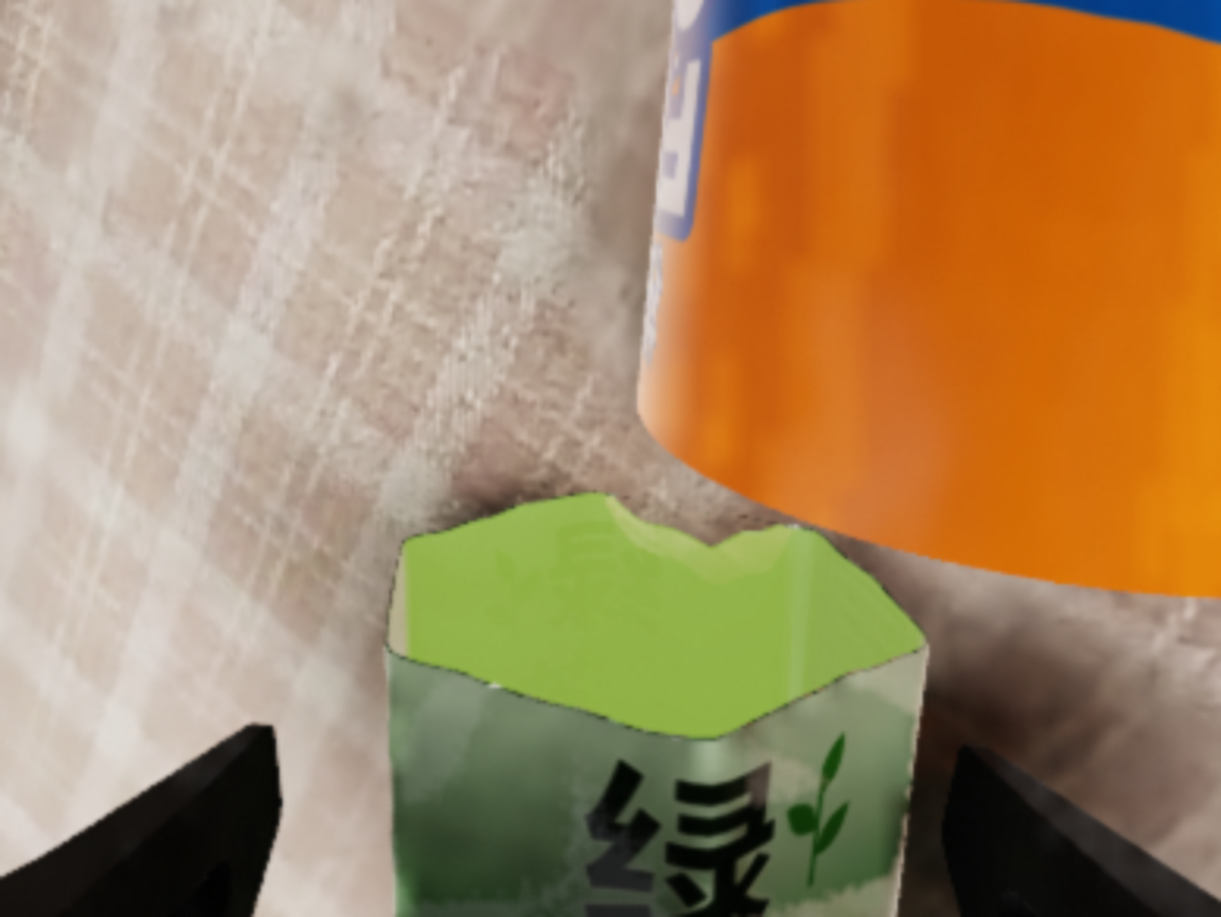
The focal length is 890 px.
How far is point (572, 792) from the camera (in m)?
0.080
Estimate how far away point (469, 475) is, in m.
0.146
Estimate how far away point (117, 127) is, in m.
0.155
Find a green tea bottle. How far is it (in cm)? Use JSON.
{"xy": [616, 818], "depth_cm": 7.9}
